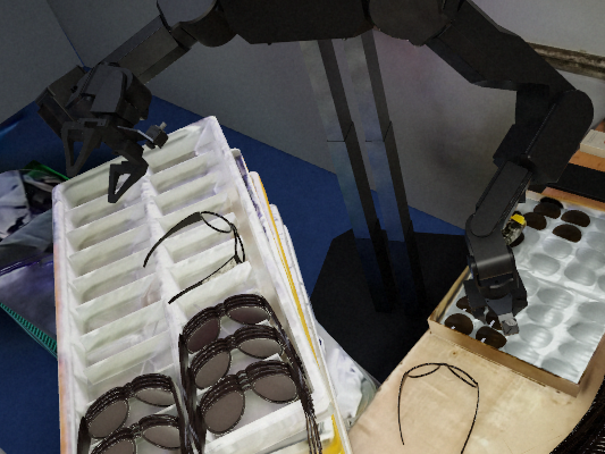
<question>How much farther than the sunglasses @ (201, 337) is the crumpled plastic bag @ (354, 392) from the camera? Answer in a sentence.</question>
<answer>My estimate is 26.8 cm.</answer>
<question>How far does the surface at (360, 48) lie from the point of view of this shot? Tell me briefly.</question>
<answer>123.9 cm, roughly.</answer>
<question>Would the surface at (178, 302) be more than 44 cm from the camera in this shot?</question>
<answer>yes</answer>
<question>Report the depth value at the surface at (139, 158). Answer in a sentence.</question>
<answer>The depth is 103.2 cm.</answer>
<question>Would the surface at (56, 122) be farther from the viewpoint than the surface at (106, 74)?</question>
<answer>yes</answer>
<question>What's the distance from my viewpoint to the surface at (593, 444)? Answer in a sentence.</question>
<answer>I'd estimate 99.9 cm.</answer>
